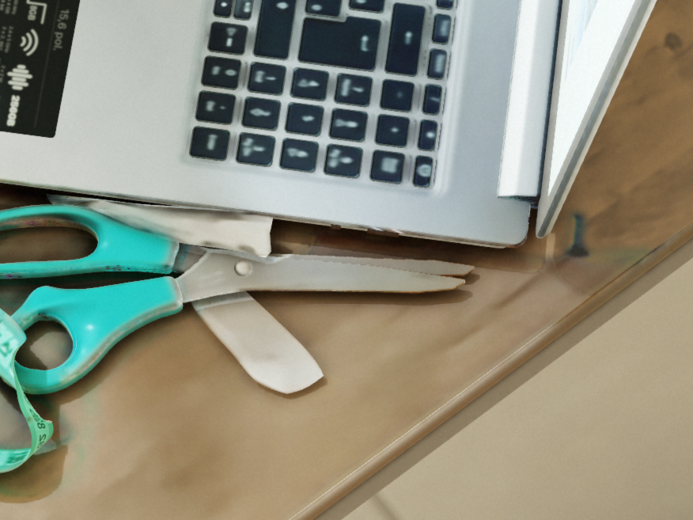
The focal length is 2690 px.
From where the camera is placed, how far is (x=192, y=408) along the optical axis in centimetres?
107.5

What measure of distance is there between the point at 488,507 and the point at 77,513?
812mm

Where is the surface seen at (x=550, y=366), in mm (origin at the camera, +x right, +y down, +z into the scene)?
(142, 75, 1879)

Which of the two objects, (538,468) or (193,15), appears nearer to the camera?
(193,15)

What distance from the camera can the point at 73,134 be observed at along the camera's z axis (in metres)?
1.099

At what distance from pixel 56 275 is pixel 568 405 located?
83.0cm

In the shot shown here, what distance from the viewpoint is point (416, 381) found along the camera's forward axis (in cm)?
108.2

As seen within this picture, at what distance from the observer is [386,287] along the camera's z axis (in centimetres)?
108.8

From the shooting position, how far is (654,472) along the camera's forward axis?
6.082 ft

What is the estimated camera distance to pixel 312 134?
3.616ft

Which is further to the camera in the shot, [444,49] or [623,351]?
[623,351]

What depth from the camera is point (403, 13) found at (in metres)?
1.123

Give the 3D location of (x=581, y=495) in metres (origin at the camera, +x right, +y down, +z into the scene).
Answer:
(0.162, 0.161, 1.847)

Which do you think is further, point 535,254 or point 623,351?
point 623,351

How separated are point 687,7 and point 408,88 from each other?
130 millimetres

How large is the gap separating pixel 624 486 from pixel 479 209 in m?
0.790

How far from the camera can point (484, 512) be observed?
1.840 meters
